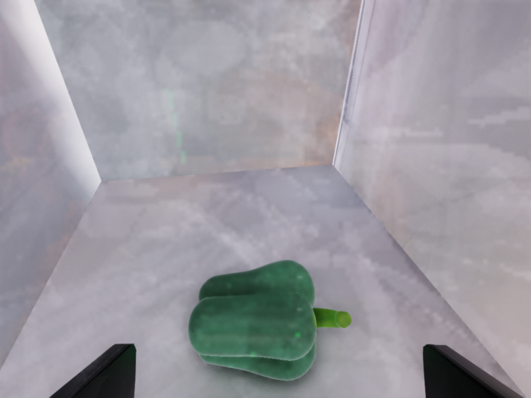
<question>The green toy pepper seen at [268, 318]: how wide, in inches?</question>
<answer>2.2 in</answer>
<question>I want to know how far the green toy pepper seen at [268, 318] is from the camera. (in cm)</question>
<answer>10.7 cm</answer>
